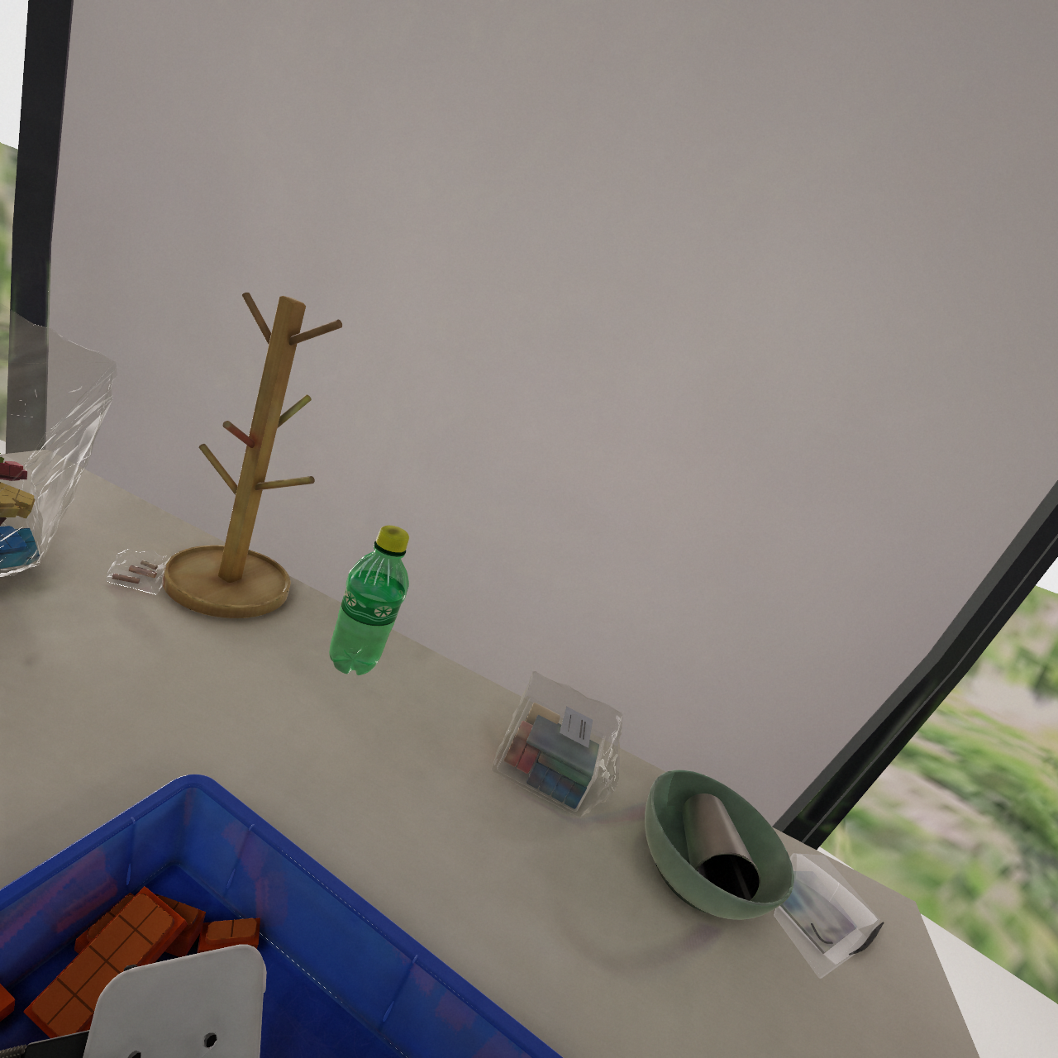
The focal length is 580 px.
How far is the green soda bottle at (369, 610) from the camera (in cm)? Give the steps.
True span: about 5.6 cm
Edges: (342, 601), (395, 619)
Span in the image = sqrt((395 - 342)^2 + (619 - 601)^2) = 56 px
Distance from the camera = focal length * true span / span in the image = 580 * 5.6 / 56 = 58.0 cm
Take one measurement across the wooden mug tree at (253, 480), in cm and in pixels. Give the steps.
True span: about 33.4 cm
Edges: (216, 617), (303, 303)
Span in the image = sqrt((303 - 216)^2 + (617 - 303)^2) = 326 px
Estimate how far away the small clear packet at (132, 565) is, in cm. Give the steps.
True span: about 5.1 cm
Edges: (115, 561), (163, 574)
Span in the image = sqrt((163 - 115)^2 + (574 - 561)^2) = 50 px
Distance from the camera = focal length * true span / span in the image = 580 * 5.1 / 50 = 59.2 cm
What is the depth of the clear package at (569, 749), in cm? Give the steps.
True span: about 12.1 cm
Edges: (510, 722), (618, 772)
Span in the image = sqrt((618 - 510)^2 + (772 - 722)^2) = 119 px
Distance from the camera = focal length * true span / span in the image = 580 * 12.1 / 119 = 59.0 cm
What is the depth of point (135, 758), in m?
0.439
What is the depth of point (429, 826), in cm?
48.3
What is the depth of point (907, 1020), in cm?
49.0
